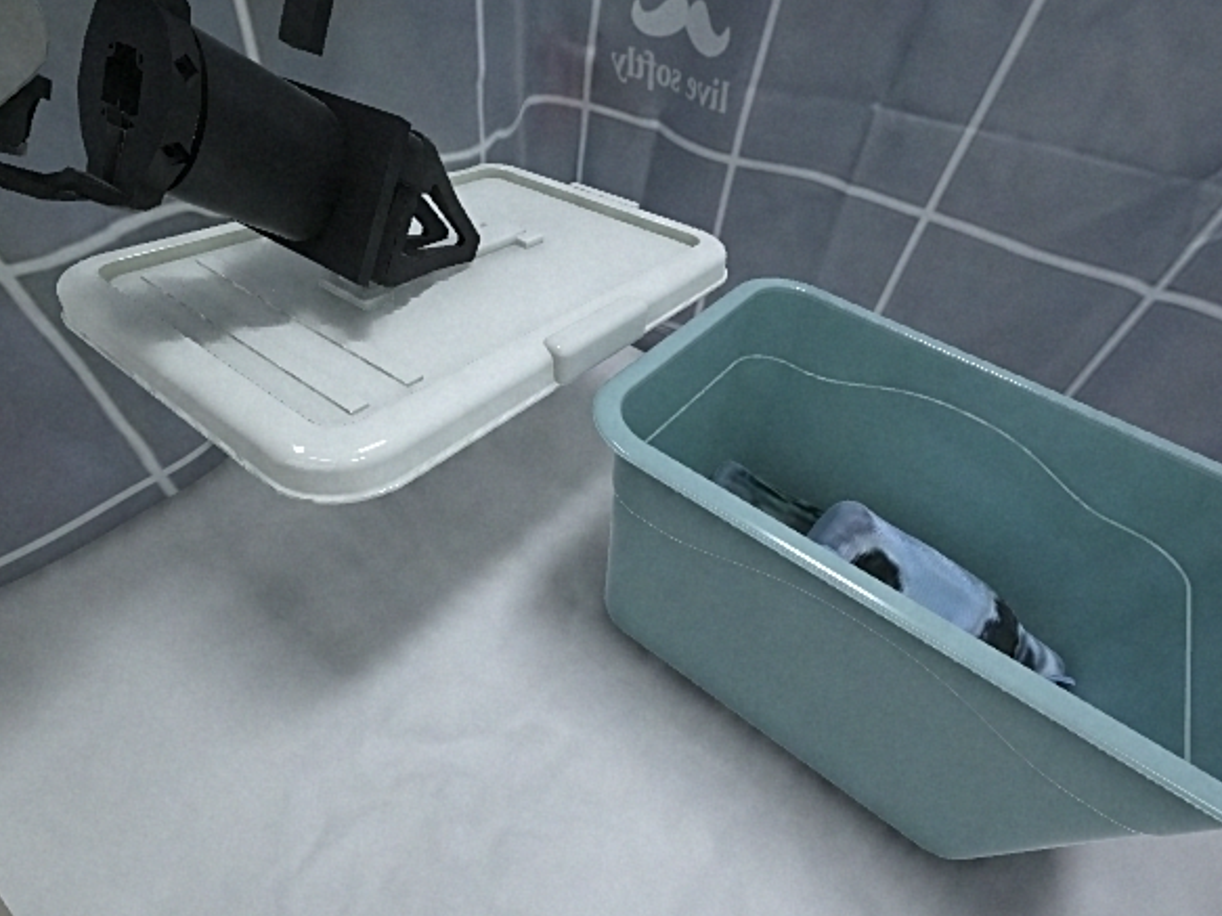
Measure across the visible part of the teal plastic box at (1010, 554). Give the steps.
Actual span ≈ 25.8 cm
Endpoints: (892, 825), (1077, 402)
Apparent span = √((1077 - 892)² + (825 - 402)²) = 462 px
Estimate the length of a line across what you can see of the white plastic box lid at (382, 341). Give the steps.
Actual span ≈ 30.9 cm
Endpoints: (153, 395), (725, 261)
Apparent span = √((725 - 153)² + (395 - 261)²) = 587 px
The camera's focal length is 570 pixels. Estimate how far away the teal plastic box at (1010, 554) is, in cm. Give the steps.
Depth = focal length × actual span / apparent span = 570 × 25.8 / 462 = 31.8 cm
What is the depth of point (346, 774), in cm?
31.7
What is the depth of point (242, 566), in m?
0.392
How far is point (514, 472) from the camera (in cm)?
48.0
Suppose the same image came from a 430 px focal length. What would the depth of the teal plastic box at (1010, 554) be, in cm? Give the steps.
Depth = focal length × actual span / apparent span = 430 × 25.8 / 462 = 24.0 cm
